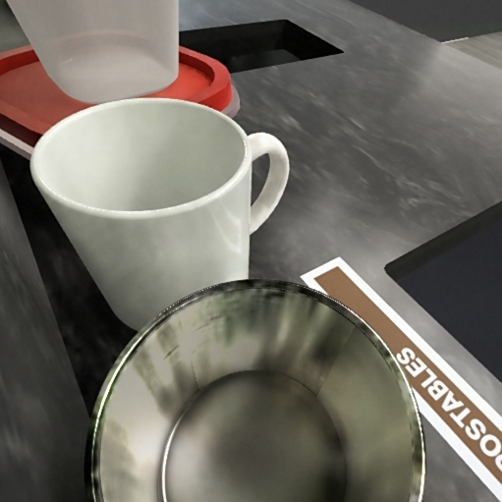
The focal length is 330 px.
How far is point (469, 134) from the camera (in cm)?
34.2
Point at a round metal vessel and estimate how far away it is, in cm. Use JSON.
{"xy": [319, 465], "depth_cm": 14.7}
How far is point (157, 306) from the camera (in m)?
0.140
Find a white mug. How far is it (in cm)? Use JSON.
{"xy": [193, 221], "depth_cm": 11.0}
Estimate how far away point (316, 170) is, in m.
0.281
